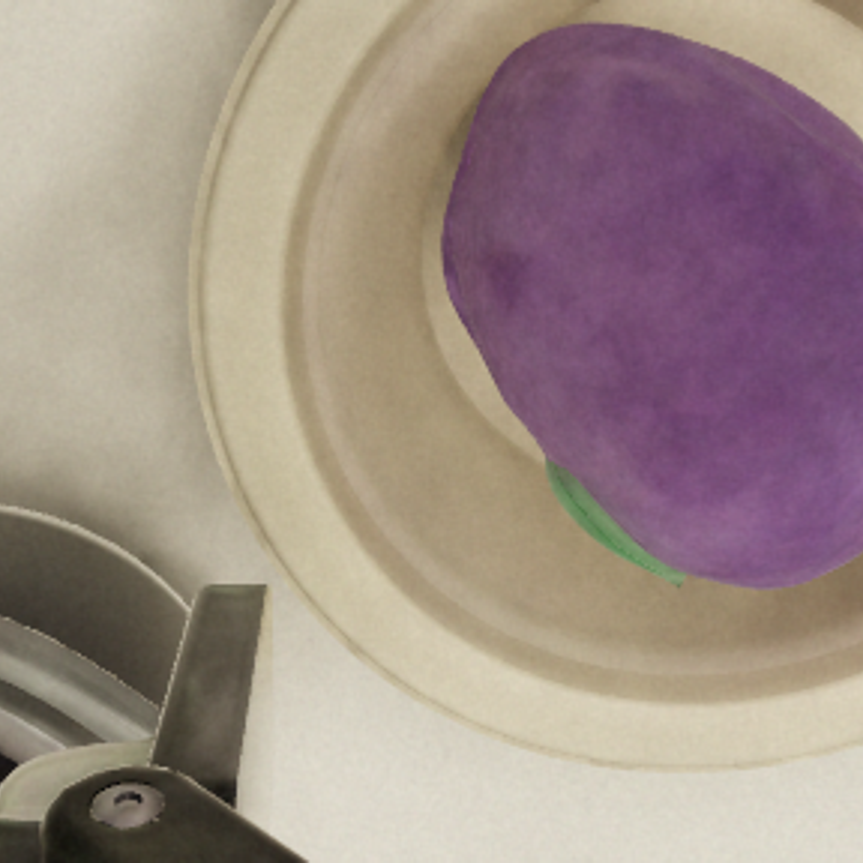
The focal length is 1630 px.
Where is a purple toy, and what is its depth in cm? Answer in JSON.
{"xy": [630, 256], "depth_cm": 21.2}
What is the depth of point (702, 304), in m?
0.210
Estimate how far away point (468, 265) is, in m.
0.231
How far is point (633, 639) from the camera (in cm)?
27.2
